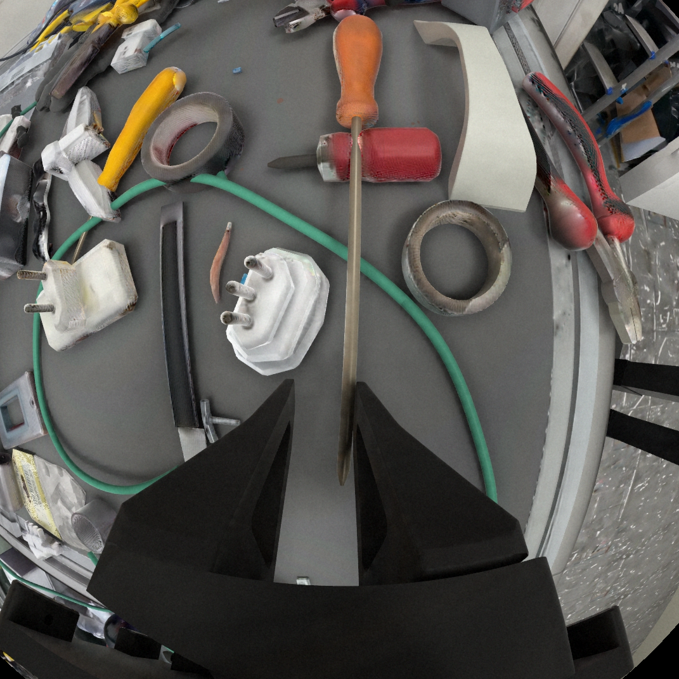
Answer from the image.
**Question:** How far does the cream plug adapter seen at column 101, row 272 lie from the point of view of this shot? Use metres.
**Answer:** about 0.132 m

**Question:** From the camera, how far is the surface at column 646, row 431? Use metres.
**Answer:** about 0.331 m

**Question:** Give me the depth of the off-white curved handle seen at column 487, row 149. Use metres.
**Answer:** about 0.115 m

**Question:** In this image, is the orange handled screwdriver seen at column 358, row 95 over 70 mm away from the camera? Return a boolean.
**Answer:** true

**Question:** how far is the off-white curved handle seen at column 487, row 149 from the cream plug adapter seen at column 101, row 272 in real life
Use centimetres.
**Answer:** about 19.8 cm

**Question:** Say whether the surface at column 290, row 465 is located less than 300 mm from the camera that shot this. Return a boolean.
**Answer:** true

